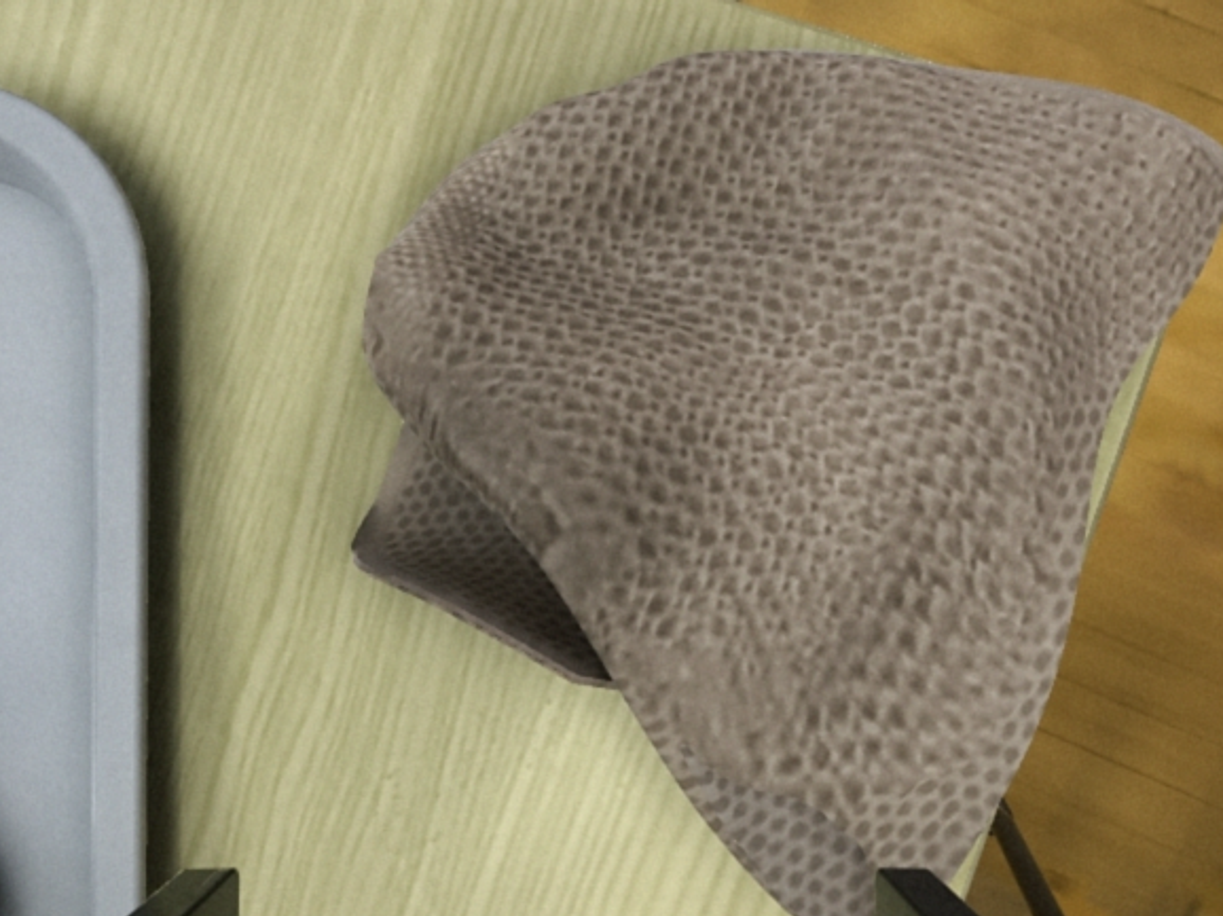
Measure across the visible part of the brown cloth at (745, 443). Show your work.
True size ≈ 15.3 cm
Edges: (366, 303), (1080, 567)
Size in the image = √((1080 - 366)² + (567 - 303)²) = 761 px
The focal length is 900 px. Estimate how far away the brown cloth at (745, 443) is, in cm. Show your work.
Depth = focal length · true size / size in the image = 900 · 15.3 / 761 = 18.1 cm
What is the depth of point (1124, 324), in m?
0.192
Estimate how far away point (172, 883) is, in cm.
11.3
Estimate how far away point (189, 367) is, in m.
0.229
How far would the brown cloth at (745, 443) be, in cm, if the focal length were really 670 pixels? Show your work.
Depth = focal length · true size / size in the image = 670 · 15.3 / 761 = 13.5 cm
